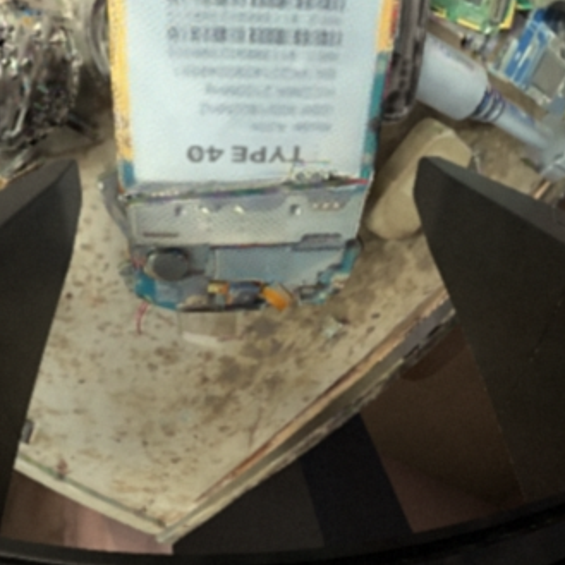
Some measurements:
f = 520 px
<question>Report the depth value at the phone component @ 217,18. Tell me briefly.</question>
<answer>About 9.1 centimetres from the camera.</answer>
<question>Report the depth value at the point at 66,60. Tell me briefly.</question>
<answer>About 9.6 centimetres from the camera.</answer>
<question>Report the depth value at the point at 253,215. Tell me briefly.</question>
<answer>About 12.1 centimetres from the camera.</answer>
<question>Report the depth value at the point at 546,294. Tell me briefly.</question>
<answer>About 7.3 centimetres from the camera.</answer>
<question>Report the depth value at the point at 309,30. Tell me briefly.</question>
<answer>About 9.5 centimetres from the camera.</answer>
